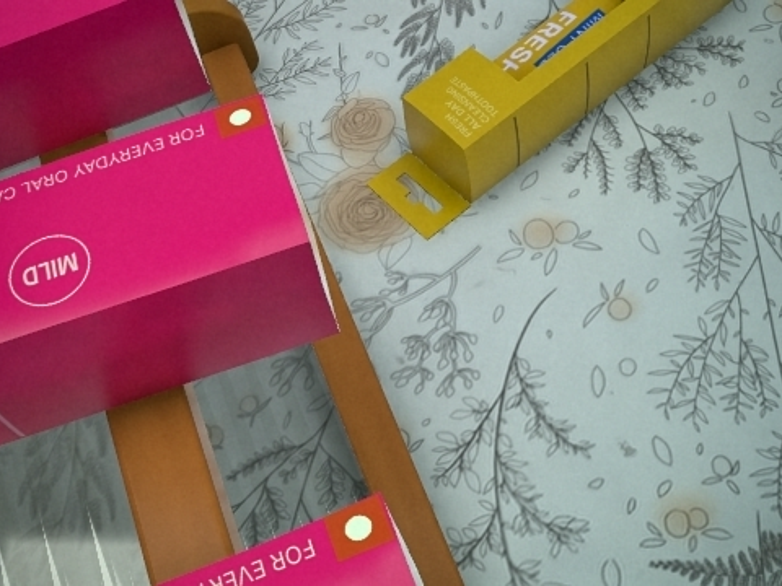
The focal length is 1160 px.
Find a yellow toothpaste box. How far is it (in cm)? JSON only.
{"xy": [536, 98], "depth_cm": 41.3}
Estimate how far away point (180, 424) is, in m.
0.222
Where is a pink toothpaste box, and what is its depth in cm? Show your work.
Location: (127, 275)
Edges: (16, 174), (96, 413)
Size in the image = sqrt((96 - 16)**2 + (413 - 174)**2) = 252 px
Physical size ~ 4.7 cm
Distance from the camera = focal length * physical size / size in the image = 1160 * 4.7 / 252 = 21.6 cm
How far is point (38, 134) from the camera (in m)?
0.257
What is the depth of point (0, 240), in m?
0.208
